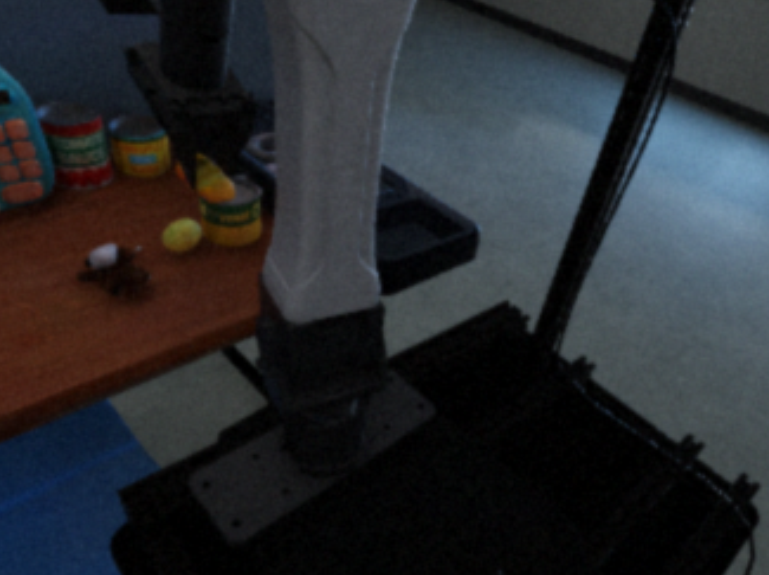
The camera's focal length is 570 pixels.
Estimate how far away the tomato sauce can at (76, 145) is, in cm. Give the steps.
Actual span: about 10.4 cm
Opposite edges: (65, 104), (88, 188)
Apparent span = sqrt((88 - 65)^2 + (188 - 104)^2) = 87 px
Distance from the camera = focal length * actual span / apparent span = 570 * 10.4 / 87 = 68.1 cm
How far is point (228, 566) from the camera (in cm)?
44.2
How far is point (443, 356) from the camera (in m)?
0.620
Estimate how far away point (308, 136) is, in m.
0.284
